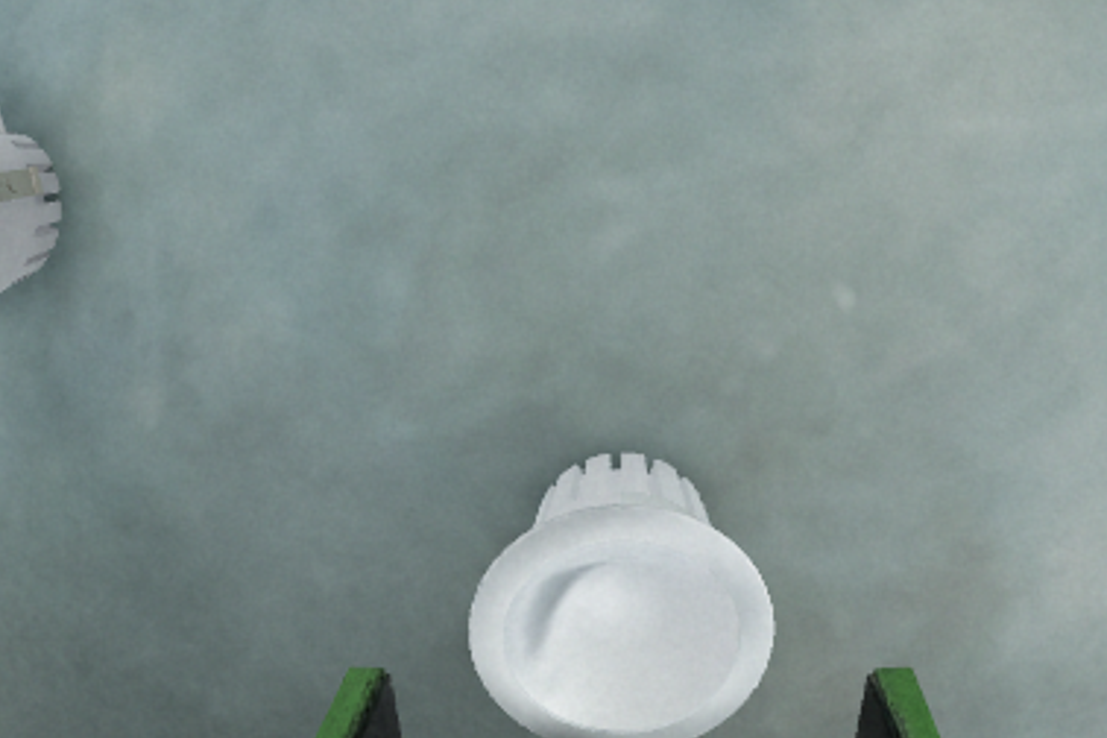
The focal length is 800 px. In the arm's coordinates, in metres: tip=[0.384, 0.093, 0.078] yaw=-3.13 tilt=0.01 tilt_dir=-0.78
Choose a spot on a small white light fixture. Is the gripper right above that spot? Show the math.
Small white light fixture: pixel (566, 613)
Going straight down, the gripper lands at: (631, 596)
Gap right in the image ≈ -0.015 m
Gap up in the image ≈ -0.006 m
Image right, in the arm's axes = (cos(yaw), sin(yaw)) = (cos(-3.13), sin(-3.13)) = (-1.000, -0.012)
Image up, in the arm's axes = (-sin(yaw), cos(yaw)) = (0.012, -1.000)
Move = gap right × image right + gap up × image up = -0.015 × (-1.000, -0.012) + (-0.006) × (0.012, -1.000) = (0.015, 0.006) m
Target = tip + move = (0.384, 0.093) + (0.015, 0.006) = (0.399, 0.099) m
Length of the move = √(0.015² + 0.006²) = 0.016 m
Lined up (within 0.02 m)? 0.016 < 0.02, so yes
